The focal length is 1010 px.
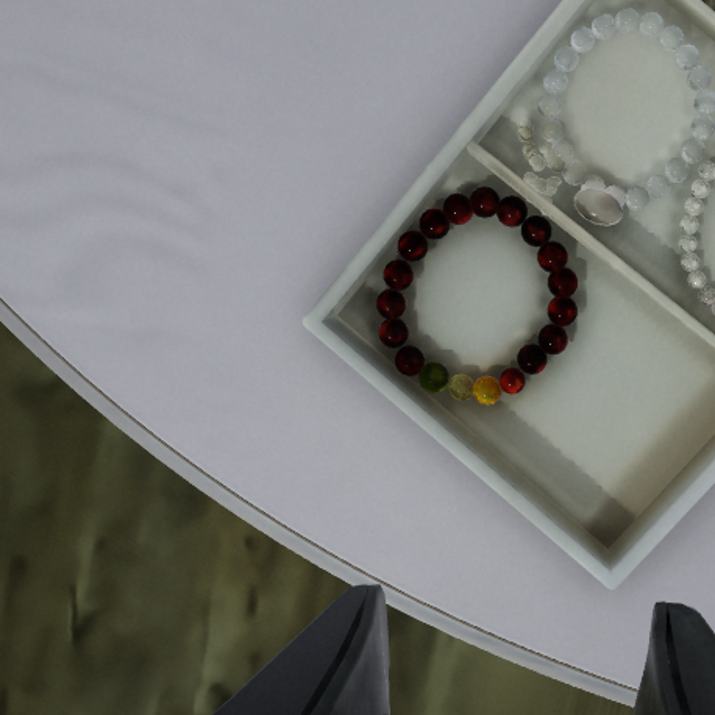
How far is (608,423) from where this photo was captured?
33.7 cm

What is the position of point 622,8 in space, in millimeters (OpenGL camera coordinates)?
(86, 114, -321)

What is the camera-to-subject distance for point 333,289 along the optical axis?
1.090ft

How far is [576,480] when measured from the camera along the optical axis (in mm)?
342

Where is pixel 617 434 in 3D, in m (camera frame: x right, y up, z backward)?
(0.089, -0.026, -0.337)

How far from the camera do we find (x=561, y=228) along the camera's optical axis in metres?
0.33

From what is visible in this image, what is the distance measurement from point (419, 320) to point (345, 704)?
27.5cm

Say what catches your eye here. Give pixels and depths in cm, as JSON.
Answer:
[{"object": "dark red bead bracelet", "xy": [534, 356], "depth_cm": 33.0}, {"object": "clear bead bracelet", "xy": [601, 203], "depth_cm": 31.9}]

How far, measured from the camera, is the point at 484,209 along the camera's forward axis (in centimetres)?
32.9

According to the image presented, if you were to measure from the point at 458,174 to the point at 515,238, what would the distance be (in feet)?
0.10

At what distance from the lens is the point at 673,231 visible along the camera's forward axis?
1.065 feet

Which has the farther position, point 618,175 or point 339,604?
point 618,175

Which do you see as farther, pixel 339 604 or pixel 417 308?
pixel 417 308

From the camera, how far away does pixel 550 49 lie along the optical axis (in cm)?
31.7

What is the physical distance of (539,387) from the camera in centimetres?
34.2

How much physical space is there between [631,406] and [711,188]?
78 mm

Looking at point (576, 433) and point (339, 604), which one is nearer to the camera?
point (339, 604)

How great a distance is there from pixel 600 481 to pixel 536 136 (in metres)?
0.12
